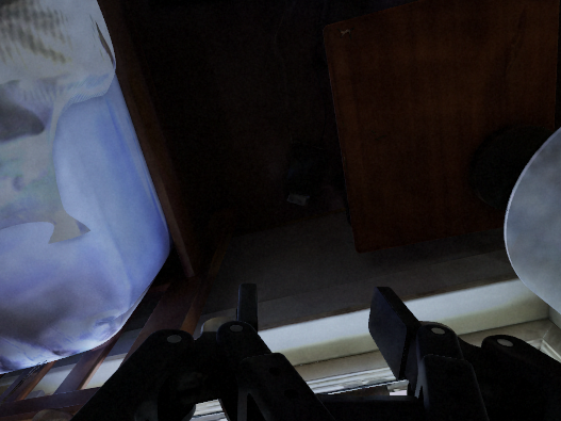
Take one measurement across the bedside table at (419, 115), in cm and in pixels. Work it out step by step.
Real span ≈ 36.8 cm
Edge pixels: (337, 131), (555, 90)
Span in pixels = √((555 - 337)² + (131 - 90)²) = 222 px
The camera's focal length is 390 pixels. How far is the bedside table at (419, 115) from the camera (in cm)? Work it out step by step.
Depth = focal length · real span / span in pixels = 390 · 36.8 / 222 = 64.6 cm
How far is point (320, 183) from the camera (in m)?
1.252
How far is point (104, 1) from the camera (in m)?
0.640
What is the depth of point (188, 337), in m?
0.117
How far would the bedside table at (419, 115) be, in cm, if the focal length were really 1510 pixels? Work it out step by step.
Depth = focal length · real span / span in pixels = 1510 · 36.8 / 222 = 250.3 cm
